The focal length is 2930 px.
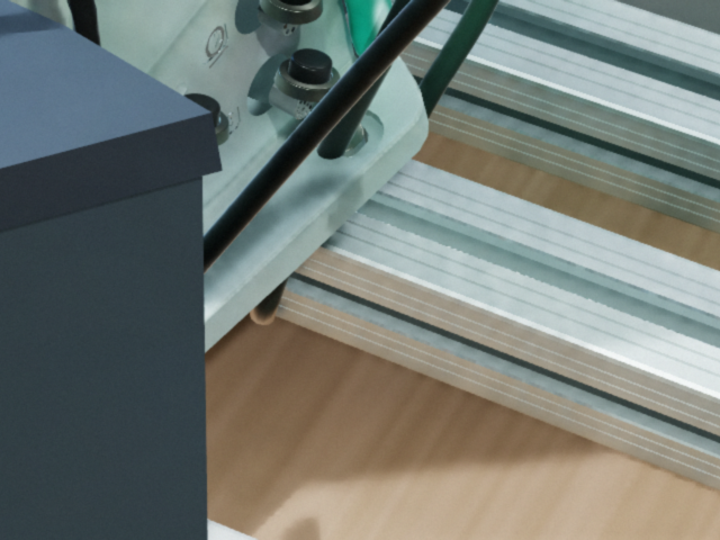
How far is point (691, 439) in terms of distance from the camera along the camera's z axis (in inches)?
29.47

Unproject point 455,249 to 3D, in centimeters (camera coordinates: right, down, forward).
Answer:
(2.5, -0.5, 76.5)

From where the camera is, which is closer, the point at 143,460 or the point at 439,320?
the point at 143,460

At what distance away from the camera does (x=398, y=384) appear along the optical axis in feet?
2.579

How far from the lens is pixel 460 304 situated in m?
0.755

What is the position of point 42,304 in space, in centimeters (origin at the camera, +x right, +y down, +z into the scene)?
(-6.0, 0.6, 55.3)

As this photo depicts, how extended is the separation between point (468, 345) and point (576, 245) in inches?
1.63

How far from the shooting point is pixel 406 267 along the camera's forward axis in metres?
0.762

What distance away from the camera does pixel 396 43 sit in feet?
1.787

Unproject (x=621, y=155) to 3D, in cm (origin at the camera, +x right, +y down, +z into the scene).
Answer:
(7.2, -3.2, 81.1)

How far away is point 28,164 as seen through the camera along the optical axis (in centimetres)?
52.6

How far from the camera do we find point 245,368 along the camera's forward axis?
0.794m

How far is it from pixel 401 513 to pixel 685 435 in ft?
0.250

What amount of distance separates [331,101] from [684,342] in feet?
0.670

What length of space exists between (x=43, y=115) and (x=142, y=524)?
0.341ft

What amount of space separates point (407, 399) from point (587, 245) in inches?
2.57

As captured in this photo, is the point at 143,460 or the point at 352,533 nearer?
the point at 143,460

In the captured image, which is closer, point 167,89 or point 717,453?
point 167,89

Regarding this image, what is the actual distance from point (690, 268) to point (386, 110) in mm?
88

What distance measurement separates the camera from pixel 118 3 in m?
0.681

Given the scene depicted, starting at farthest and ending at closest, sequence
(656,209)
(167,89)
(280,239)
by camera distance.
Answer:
1. (656,209)
2. (280,239)
3. (167,89)

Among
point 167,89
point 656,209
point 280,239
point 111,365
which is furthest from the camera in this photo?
point 656,209

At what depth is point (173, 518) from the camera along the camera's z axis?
59.8cm
